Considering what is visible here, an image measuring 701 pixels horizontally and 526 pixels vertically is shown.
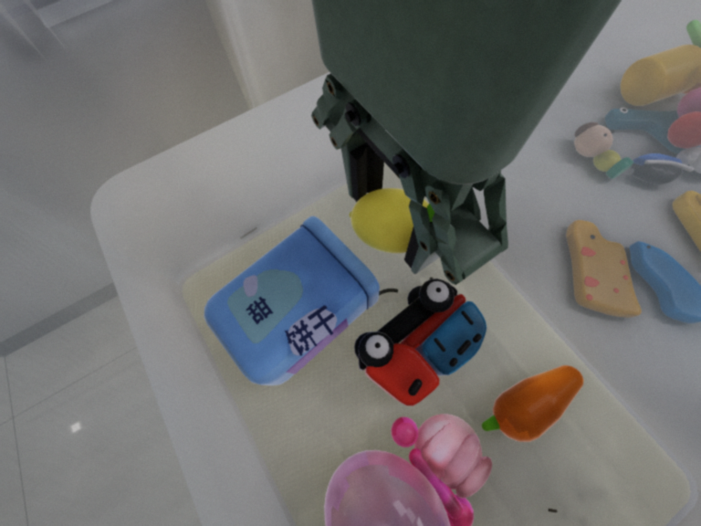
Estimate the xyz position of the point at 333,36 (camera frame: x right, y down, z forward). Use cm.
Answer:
(-0.6, -8.0, 11.6)

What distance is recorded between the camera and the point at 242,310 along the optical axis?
0.679ft

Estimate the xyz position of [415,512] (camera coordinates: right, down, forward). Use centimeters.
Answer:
(3.4, 13.1, 17.3)

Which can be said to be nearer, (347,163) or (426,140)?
(426,140)

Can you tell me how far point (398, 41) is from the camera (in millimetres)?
89

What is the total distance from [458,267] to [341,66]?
0.096m

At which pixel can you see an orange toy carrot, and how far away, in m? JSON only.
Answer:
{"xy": [526, 424], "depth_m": 0.203}

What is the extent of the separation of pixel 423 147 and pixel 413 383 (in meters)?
0.148

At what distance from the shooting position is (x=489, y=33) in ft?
0.219

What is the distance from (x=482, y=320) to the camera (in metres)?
0.216

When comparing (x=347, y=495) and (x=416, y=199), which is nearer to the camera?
(x=416, y=199)

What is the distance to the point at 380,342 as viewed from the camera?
209 millimetres

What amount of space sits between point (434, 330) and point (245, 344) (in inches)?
4.75

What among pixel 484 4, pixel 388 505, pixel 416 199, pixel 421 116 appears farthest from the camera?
pixel 388 505

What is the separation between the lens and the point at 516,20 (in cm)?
6.3

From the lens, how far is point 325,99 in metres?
0.172

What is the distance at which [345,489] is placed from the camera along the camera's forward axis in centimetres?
18.2

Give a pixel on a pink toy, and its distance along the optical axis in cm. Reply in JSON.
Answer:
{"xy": [384, 501], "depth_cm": 17.4}

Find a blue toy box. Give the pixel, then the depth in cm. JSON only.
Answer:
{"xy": [335, 290], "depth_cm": 20.9}
